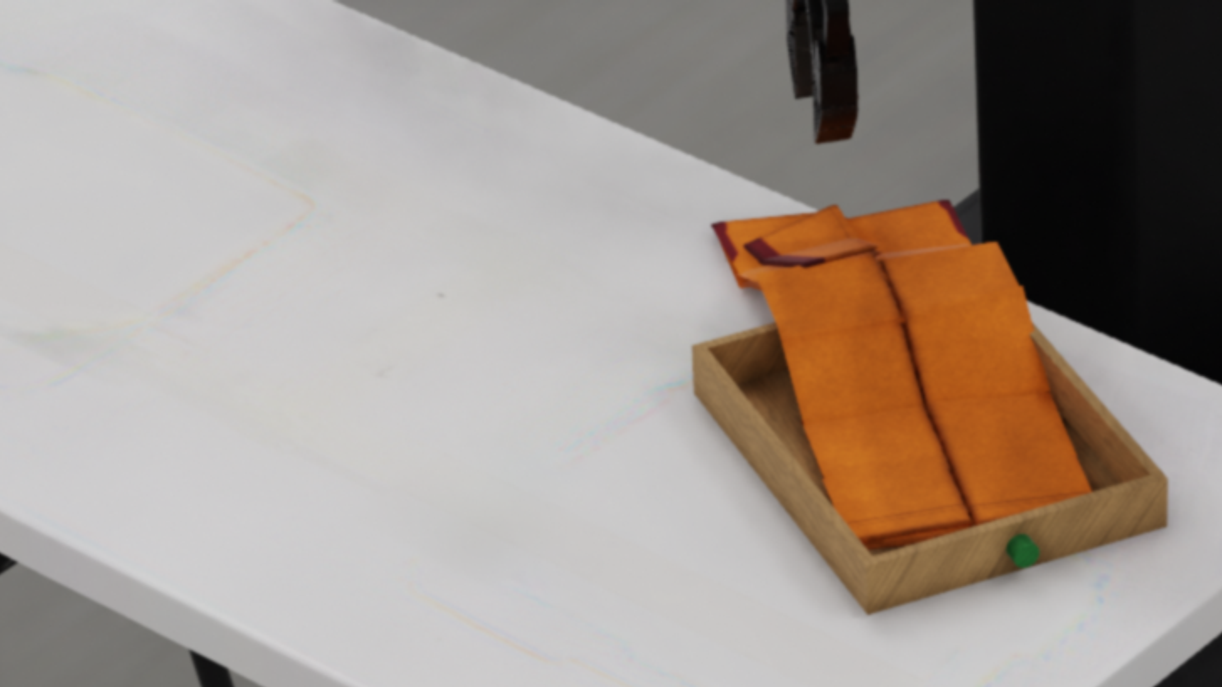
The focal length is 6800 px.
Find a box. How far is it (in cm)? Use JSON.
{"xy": [767, 435], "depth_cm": 441.9}
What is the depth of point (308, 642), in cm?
431.7
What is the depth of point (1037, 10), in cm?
504.8
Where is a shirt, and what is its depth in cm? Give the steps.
Location: (933, 440)
Edge pixels: (795, 394), (1030, 314)
Apparent size = sqrt((1030 - 795)^2 + (394 - 314)^2) = 248 px
Physical size ≈ 16.7 cm
Distance from the camera = focal length * physical size / apparent size = 6800 * 16.7 / 248 = 457.9 cm
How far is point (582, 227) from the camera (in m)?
4.69
